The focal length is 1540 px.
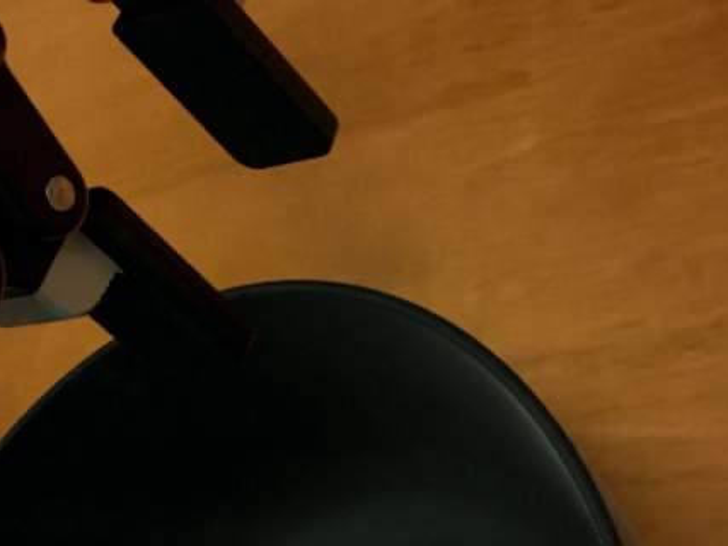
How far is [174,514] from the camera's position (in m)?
0.31

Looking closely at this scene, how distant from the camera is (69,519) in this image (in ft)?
1.00

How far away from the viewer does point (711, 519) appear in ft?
0.88

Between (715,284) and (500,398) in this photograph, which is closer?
(500,398)

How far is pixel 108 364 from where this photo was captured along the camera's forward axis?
28.7cm

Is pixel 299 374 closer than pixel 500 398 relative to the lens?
No

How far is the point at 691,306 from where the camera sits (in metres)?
0.29

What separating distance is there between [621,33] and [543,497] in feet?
0.34

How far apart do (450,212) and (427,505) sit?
68mm

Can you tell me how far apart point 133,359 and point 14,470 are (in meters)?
0.03

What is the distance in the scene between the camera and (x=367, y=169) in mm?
352

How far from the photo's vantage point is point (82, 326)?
0.40 metres

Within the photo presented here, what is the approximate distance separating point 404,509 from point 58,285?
107 mm

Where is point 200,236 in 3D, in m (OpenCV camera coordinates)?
(-0.040, -0.009, 0.380)

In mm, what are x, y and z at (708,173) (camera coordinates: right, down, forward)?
(66, -19, 295)

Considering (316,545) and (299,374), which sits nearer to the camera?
(299,374)

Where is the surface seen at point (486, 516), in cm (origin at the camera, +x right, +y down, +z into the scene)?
(2.3, 4.5, 28.6)

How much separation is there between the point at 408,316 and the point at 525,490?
0.05 metres

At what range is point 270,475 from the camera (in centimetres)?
30.8

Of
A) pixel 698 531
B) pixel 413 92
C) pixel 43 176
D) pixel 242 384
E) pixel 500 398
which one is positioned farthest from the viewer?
pixel 413 92

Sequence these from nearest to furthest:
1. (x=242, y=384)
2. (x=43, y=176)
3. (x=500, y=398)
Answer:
1. (x=43, y=176)
2. (x=500, y=398)
3. (x=242, y=384)

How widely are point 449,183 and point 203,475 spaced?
8.3 cm

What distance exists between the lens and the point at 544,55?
0.33 metres
